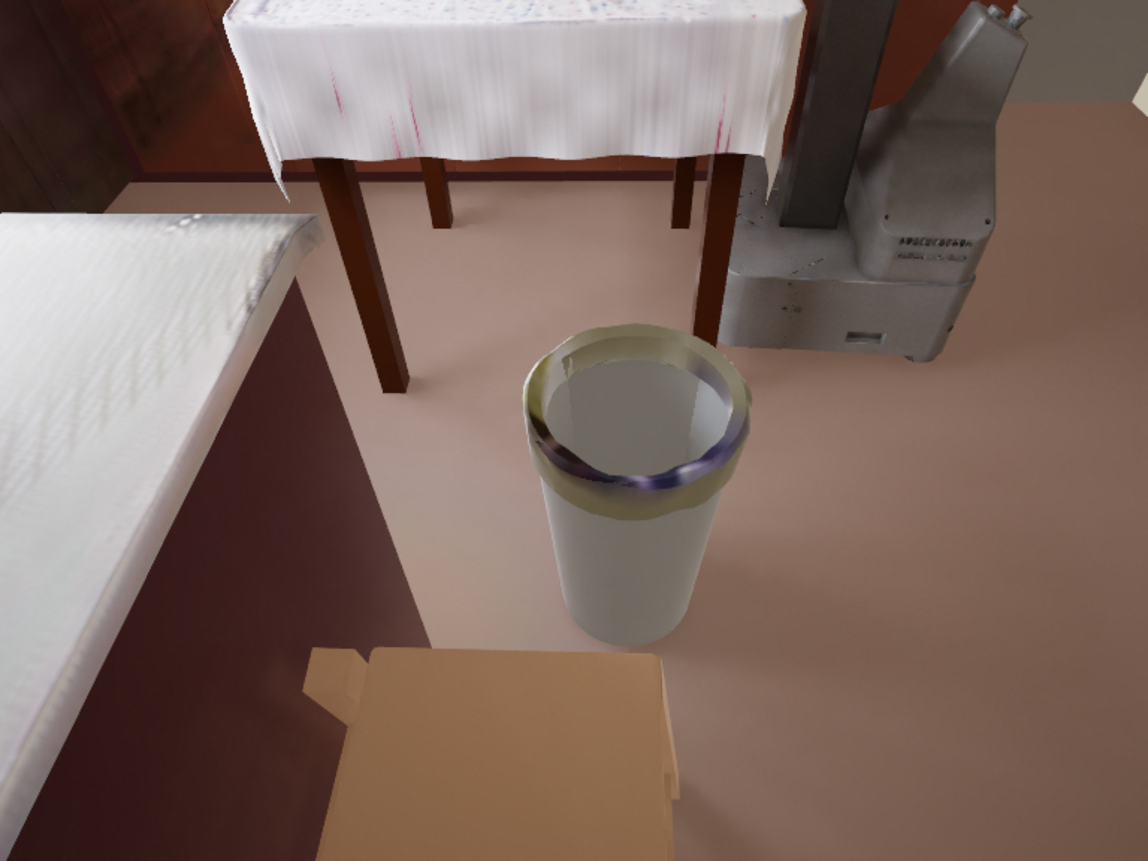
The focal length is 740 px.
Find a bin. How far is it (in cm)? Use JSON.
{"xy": [642, 446], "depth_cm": 119.1}
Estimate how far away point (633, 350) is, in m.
1.04
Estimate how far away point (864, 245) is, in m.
1.47
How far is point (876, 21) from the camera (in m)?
1.29
